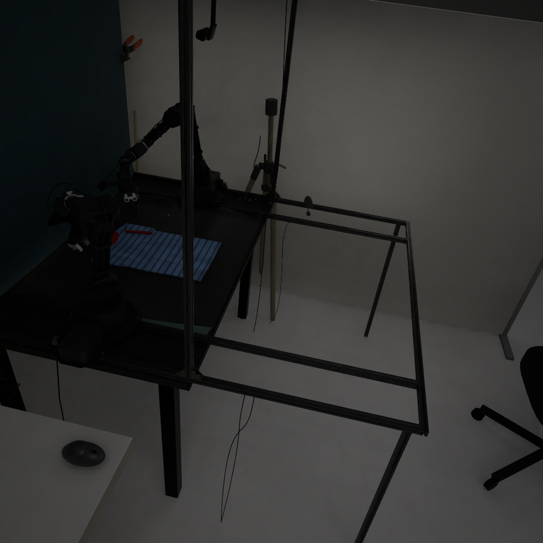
- What distance is pixel (x=63, y=53) from the camera at?
- The depth is 1.63m.
- The mouse located at (x=96, y=455) is how far from pixel (x=63, y=53)?
- Best guess: 1.36m.
- Estimate depth: the mouse located at (x=96, y=455).
- Approximately 1.09m.
- Identify whichever of pixel (x=65, y=2) and pixel (x=396, y=233) lies farther from the camera.
- It would be pixel (x=396, y=233).
- How far off is pixel (x=169, y=375) from whoever took this picture?
- Looks like 1.32m.
- distance from pixel (x=330, y=366) to pixel (x=169, y=375)?
- They're about 0.47m apart.
- What's the range from the camera to pixel (x=330, y=366)?
- Pixel (x=330, y=366) sits about 1.39m away.
